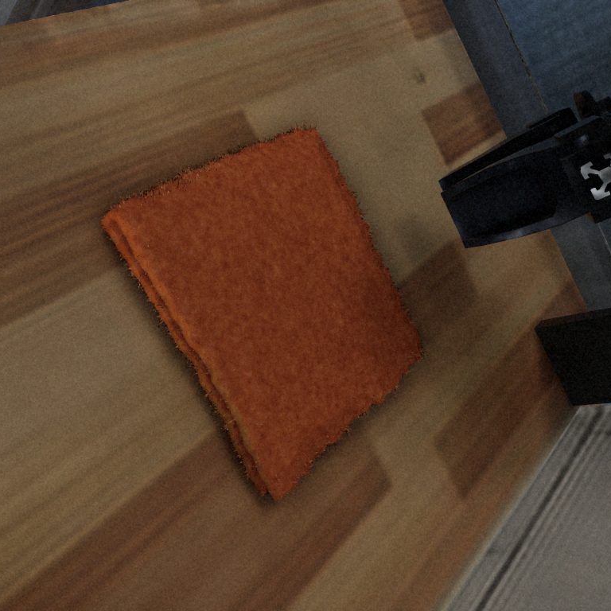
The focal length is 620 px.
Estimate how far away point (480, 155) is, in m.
0.250
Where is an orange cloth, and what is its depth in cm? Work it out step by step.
Pixel: (320, 289)
Opposite edges: (202, 165), (353, 423)
Apparent size = √((353 − 202)² + (423 − 165)²) = 299 px
True size ≈ 10.2 cm
Depth = focal length × true size / apparent size = 620 × 10.2 / 299 = 21.2 cm
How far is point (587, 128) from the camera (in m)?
0.178
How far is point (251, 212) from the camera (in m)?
0.207
